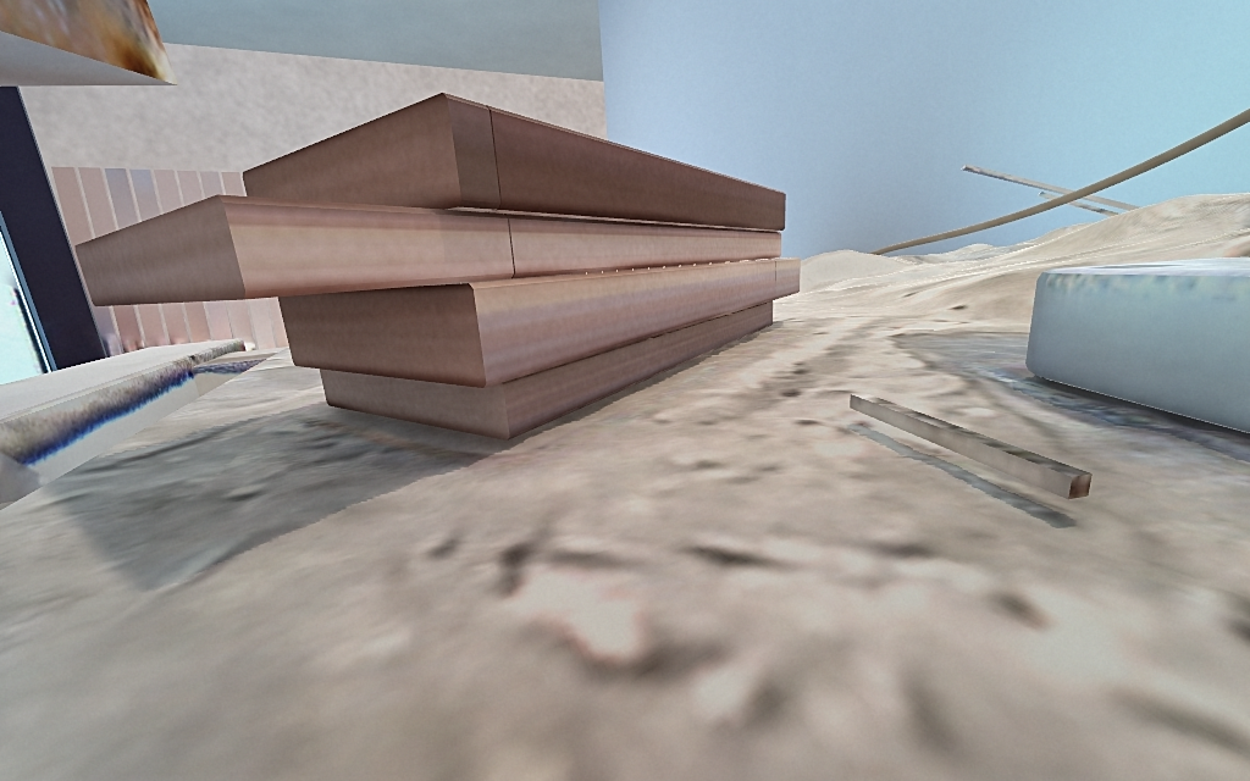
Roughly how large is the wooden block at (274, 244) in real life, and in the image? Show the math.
Actual size ~ 8.3 cm
Endpoints: (76, 254), (508, 233)
Size in pixels = sqrt((508 - 76)**2 + (254 - 233)**2) = 433 px
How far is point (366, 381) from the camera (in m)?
0.126
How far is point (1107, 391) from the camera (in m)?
0.102
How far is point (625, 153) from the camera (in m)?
0.117
